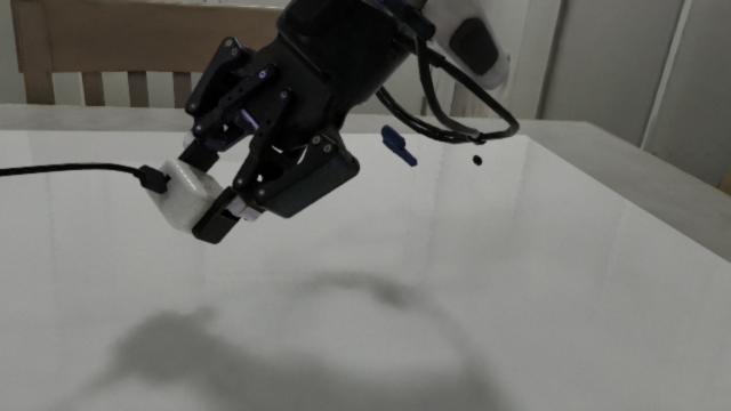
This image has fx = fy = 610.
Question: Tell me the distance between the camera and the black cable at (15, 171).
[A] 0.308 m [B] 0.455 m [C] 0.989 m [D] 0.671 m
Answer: A

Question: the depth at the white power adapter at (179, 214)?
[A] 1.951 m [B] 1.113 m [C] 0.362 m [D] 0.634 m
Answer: C

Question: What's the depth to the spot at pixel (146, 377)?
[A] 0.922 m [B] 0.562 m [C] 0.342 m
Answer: C

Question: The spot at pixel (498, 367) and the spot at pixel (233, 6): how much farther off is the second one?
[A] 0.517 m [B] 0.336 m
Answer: A

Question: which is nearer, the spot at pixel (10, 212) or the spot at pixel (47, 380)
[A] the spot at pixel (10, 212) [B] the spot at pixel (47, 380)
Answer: B

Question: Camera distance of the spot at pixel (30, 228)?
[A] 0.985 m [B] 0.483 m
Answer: B

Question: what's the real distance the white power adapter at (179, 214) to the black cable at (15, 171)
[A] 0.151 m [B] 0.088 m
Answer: B

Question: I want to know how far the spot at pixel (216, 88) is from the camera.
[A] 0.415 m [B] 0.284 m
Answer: A

